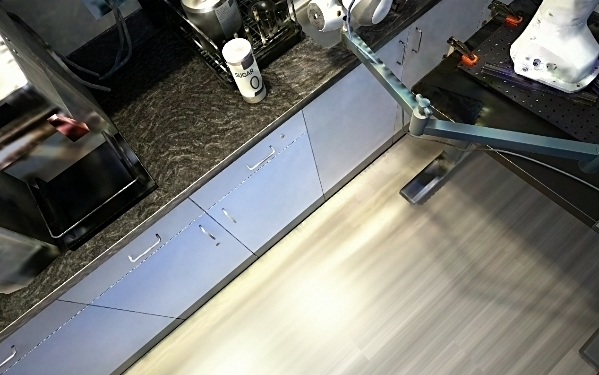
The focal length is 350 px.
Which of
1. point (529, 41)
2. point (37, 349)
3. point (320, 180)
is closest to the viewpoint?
point (529, 41)

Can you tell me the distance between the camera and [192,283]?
143.0 centimetres

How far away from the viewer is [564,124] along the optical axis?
0.942 metres

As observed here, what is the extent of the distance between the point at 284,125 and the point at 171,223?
45.4 centimetres

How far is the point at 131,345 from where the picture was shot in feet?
4.781

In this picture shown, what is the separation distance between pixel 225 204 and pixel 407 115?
103.1cm

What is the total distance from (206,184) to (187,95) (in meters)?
0.308

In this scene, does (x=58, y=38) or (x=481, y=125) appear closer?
(x=481, y=125)

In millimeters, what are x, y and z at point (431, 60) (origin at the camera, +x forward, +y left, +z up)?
(1467, -547, 527)

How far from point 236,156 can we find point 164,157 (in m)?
0.213

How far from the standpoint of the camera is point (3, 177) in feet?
3.221

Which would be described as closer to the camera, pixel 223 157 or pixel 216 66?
pixel 223 157

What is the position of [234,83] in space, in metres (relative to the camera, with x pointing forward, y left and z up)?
(1.075, 0.199, 0.316)

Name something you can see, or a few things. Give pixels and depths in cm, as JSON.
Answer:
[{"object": "sugar canister", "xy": [254, 91], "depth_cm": 102.5}]

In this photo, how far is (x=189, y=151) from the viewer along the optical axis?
1.034 metres

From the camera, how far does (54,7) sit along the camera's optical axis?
1.035 metres

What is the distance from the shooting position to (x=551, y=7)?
0.838 metres

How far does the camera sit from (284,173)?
1.302 m
